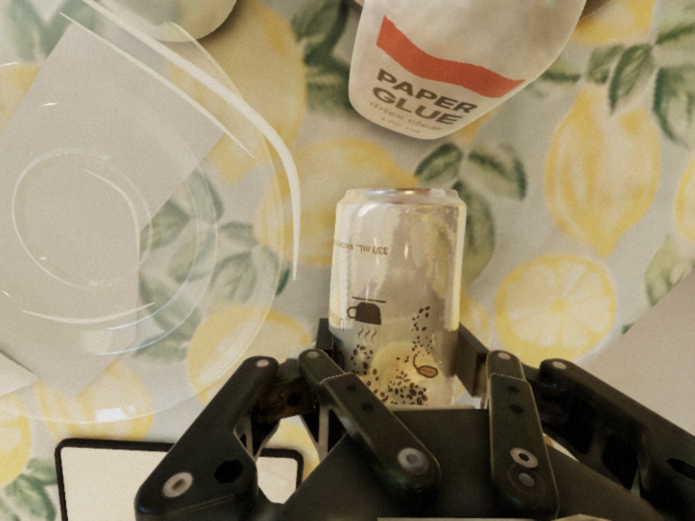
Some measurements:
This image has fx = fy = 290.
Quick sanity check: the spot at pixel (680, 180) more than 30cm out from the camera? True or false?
False

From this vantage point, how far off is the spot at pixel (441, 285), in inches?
~4.6in

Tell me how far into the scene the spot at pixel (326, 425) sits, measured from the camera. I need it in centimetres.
~9.2cm

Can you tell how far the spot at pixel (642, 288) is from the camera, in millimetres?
~182mm

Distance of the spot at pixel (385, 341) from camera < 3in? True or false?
False

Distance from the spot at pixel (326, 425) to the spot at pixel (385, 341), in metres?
~0.042m

